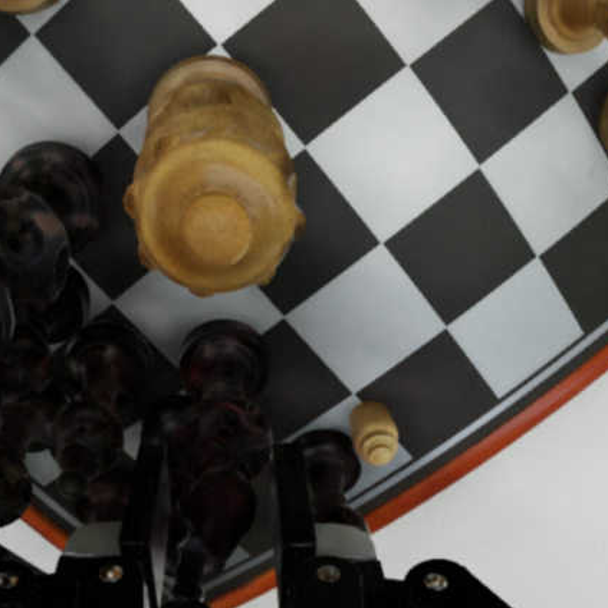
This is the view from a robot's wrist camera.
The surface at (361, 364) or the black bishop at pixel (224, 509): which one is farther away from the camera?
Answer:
the surface at (361, 364)
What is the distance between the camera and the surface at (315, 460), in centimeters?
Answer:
21.9 cm
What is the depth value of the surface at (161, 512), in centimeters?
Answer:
13.7 cm
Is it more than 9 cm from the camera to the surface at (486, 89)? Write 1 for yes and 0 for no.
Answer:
1
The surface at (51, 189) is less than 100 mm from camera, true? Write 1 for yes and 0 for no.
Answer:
0
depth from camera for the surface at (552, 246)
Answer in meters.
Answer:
0.206 m
